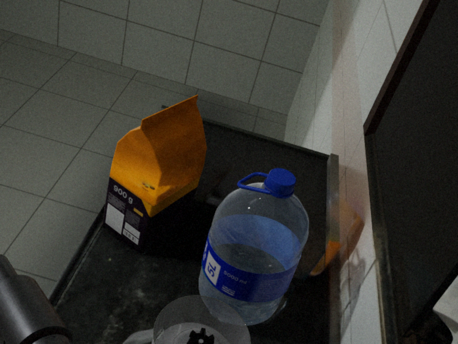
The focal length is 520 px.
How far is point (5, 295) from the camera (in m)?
0.514
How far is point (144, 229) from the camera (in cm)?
102.1
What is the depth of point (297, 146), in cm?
150.7
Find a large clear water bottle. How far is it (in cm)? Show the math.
Position in the image: (265, 221)
Edges: (209, 230), (296, 266)
Size in the image = sqrt((296 - 209)^2 + (266 - 230)^2) = 94 px
Actual size ≈ 16.6 cm
Depth = focal length * actual size / size in the image = 520 * 16.6 / 94 = 91.8 cm
